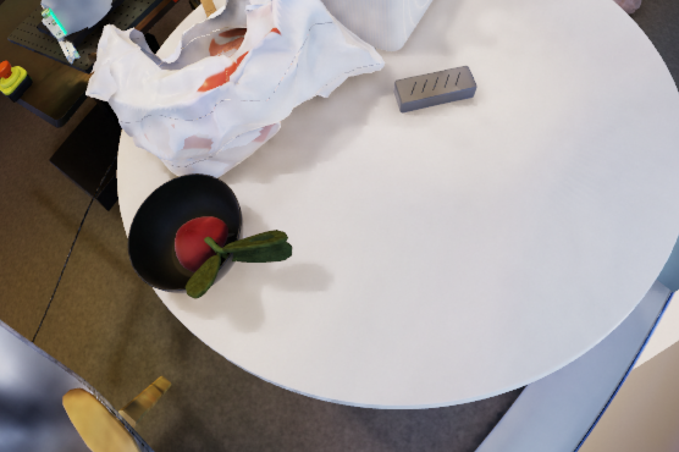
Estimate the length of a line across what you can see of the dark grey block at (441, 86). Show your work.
Actual span ≈ 12.7 cm
Edges: (395, 97), (474, 79)
Span in pixels = √((474 - 395)² + (97 - 79)²) = 81 px
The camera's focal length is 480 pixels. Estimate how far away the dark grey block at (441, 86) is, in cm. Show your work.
Depth = focal length · actual span / span in pixels = 480 · 12.7 / 81 = 75.3 cm
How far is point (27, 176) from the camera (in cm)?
168.8
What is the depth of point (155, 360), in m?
1.303
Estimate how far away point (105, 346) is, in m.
1.329
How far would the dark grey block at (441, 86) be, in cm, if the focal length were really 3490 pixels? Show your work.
Depth = focal length · actual span / span in pixels = 3490 · 12.7 / 81 = 547.2 cm
